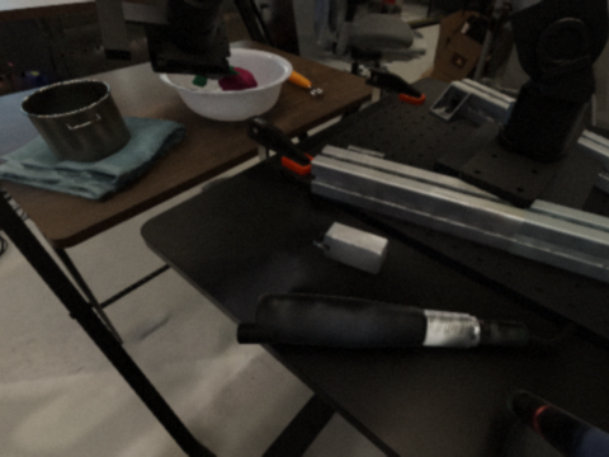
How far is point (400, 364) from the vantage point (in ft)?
0.790

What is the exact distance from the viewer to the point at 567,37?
24.7 cm

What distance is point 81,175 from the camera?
44.4 cm

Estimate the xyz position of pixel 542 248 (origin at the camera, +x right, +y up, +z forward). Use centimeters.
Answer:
(20.6, -1.7, 27.9)

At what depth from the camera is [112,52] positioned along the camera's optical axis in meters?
0.418

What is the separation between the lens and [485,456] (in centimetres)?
19.7

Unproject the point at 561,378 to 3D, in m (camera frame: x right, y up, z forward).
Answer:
(0.183, -0.107, 0.227)

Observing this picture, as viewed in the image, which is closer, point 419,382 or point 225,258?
point 419,382

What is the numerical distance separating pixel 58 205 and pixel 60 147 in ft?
0.227

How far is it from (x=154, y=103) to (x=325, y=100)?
0.306 metres

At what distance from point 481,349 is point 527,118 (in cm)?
22.0

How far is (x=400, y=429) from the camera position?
0.211 meters

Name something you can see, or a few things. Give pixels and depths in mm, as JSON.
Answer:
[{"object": "light blue towel", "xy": [29, 159], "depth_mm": 471}, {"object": "black cylinder", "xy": [341, 324], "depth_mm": 231}, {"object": "steel pot", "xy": [81, 122], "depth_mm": 430}, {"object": "white charger", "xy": [354, 248], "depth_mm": 294}]

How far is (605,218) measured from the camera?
26.9 centimetres

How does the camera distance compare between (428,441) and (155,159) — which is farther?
(155,159)

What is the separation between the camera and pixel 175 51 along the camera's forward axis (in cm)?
46.5

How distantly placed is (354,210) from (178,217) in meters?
0.179

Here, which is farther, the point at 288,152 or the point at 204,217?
the point at 288,152
